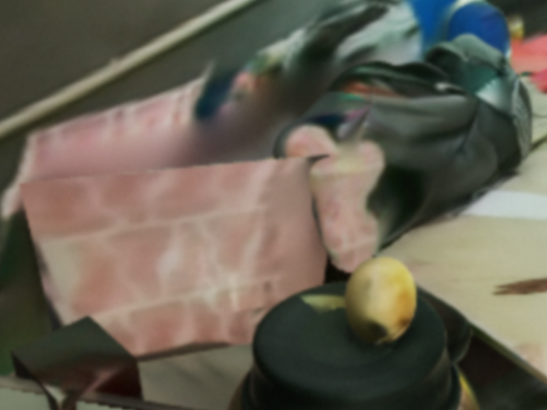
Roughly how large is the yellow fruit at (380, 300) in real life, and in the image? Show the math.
Physical size ≈ 9.6 cm
Endpoints: (380, 257), (380, 344)
Size in pixels = 344 − 257 = 87 px
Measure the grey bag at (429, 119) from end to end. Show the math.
Physical size ≈ 31.7 cm
Endpoints: (311, 194), (512, 68)
Size in pixels = √((512 − 311)² + (194 − 68)²) = 237 px
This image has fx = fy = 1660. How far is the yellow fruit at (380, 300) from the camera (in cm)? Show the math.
Distance = focal length × physical size / size in pixels = 1660 × 9.6 / 87 = 183.2 cm
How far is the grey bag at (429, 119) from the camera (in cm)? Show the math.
Distance = focal length × physical size / size in pixels = 1660 × 31.7 / 237 = 222.0 cm
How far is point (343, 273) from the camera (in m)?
2.286
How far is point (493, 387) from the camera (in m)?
2.074
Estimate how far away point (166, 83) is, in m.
2.113
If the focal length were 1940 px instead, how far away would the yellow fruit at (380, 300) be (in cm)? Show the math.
Distance = focal length × physical size / size in pixels = 1940 × 9.6 / 87 = 214.1 cm
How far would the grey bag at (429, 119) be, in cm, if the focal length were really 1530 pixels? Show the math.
Distance = focal length × physical size / size in pixels = 1530 × 31.7 / 237 = 204.6 cm
